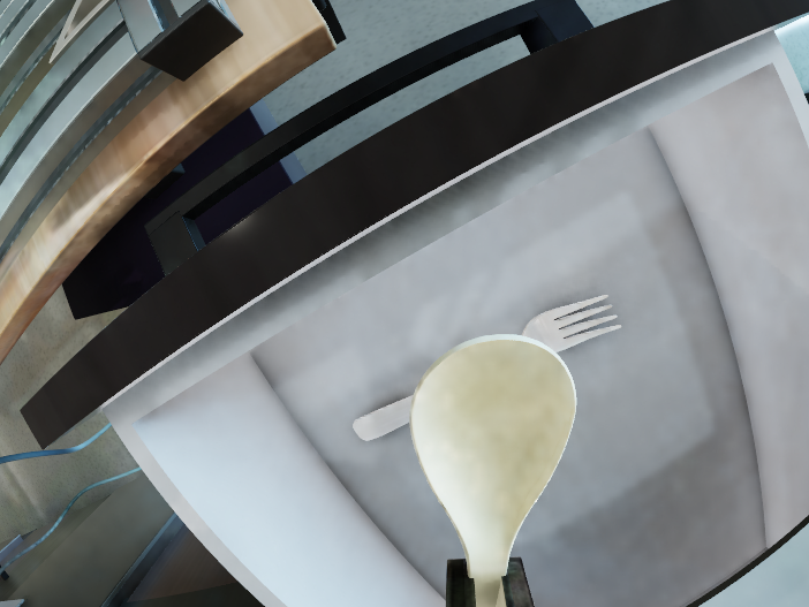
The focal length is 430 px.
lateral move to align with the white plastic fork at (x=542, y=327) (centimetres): 5.1 to the right
